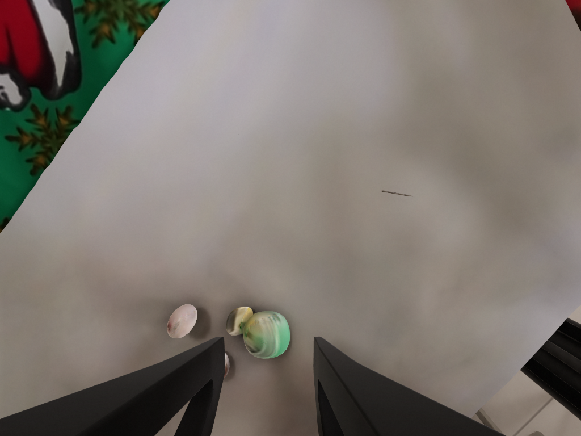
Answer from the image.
the pink oval bead located at (184,320) range from camera ... 5.2 in
the spot at pixel (206,43) camera distance ... 5.2 in
the spot at pixel (513,357) camera range ... 5.8 in
